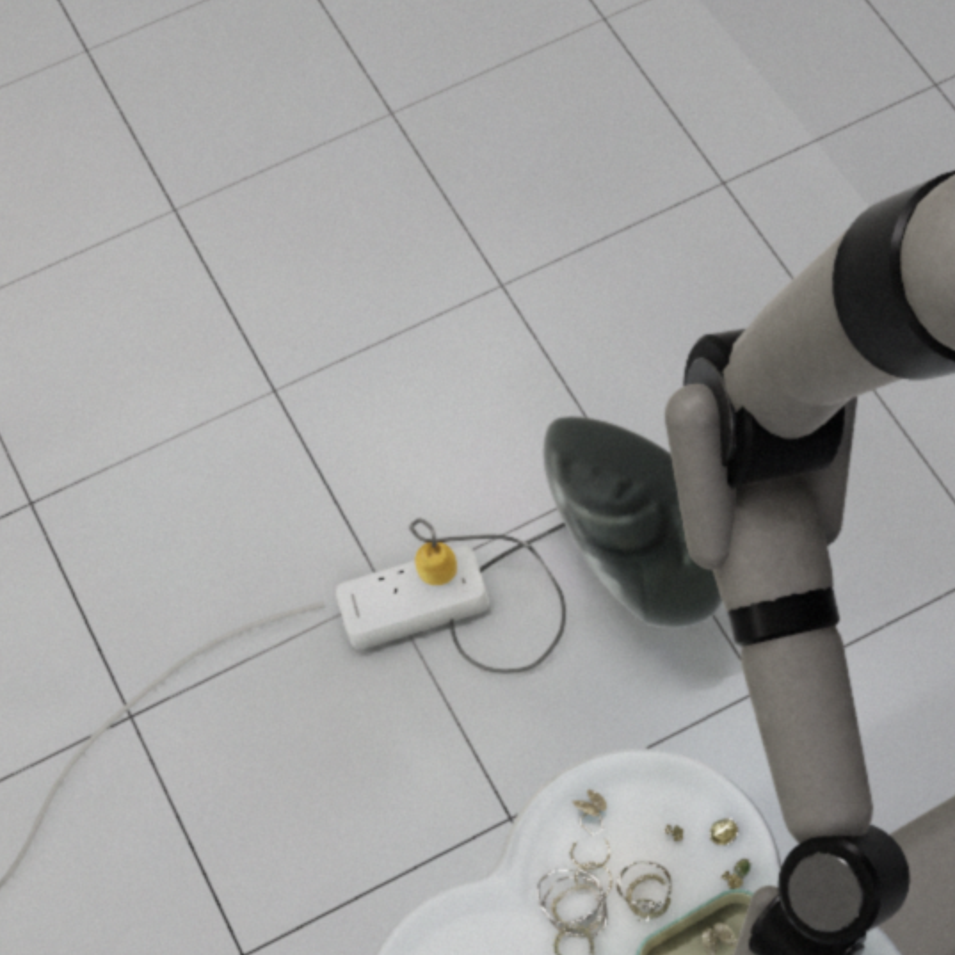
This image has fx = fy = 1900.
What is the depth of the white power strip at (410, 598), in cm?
201.8
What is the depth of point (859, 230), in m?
0.881
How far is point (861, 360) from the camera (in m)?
0.919
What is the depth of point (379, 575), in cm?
204.8
